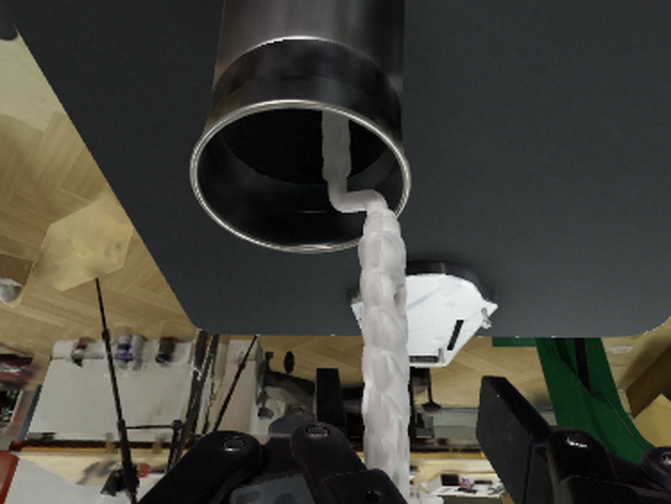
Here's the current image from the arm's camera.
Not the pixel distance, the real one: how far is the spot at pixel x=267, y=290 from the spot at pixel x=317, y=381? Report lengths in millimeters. about 570 mm
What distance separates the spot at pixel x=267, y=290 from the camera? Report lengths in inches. about 28.0 in
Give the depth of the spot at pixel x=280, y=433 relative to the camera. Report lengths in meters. about 0.124 m
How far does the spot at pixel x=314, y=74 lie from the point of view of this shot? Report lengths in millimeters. about 177 mm
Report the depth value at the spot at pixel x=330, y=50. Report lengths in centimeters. about 18.6 cm
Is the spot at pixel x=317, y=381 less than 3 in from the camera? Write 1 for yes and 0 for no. 0
